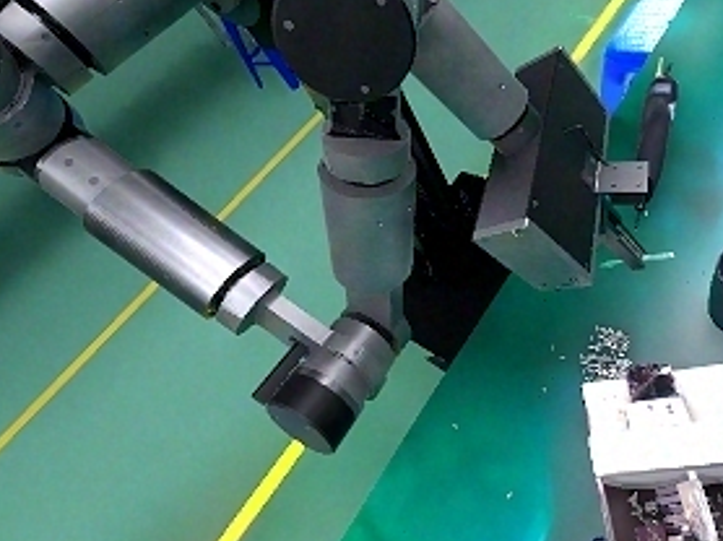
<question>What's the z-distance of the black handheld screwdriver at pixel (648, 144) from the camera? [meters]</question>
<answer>roughly 0.54 meters</answer>
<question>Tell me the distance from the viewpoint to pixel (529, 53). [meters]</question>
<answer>roughly 1.96 meters</answer>
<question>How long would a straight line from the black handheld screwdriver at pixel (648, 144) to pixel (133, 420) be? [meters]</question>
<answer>roughly 1.91 meters</answer>
